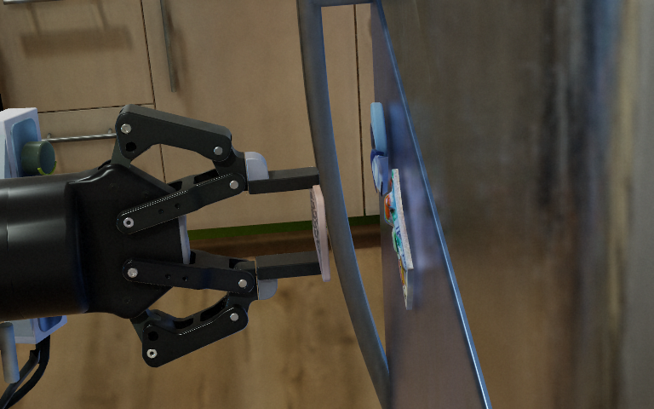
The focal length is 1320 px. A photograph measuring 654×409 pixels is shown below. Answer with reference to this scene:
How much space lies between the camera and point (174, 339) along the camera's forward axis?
69.6 centimetres

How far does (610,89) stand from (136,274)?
1.204 feet

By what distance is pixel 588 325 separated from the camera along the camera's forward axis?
16.04 inches

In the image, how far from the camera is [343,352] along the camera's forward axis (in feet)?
8.541

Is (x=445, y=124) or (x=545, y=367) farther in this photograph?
(x=445, y=124)

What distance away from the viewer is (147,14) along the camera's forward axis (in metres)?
2.610

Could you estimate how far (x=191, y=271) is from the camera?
68.3 cm

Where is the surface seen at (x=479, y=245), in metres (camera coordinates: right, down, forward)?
(0.064, 0.017, 0.559)

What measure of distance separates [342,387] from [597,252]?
7.026ft

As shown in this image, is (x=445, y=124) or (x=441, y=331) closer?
(x=445, y=124)

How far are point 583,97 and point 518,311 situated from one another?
121mm

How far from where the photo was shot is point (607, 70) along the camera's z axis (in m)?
0.364

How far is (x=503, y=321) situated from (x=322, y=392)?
6.606ft

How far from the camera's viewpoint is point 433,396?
81.4 centimetres

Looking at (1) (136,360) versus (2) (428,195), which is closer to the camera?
(2) (428,195)

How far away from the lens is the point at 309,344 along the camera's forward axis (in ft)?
8.634

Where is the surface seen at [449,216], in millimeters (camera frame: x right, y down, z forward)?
(61, 6, 656)

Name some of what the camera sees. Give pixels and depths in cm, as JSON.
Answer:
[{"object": "colourful rectangular magnet", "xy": [395, 215], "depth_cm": 89.6}, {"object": "desert magnet", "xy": [320, 248], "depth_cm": 65.8}, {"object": "whale magnet", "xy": [378, 148], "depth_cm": 99.1}]
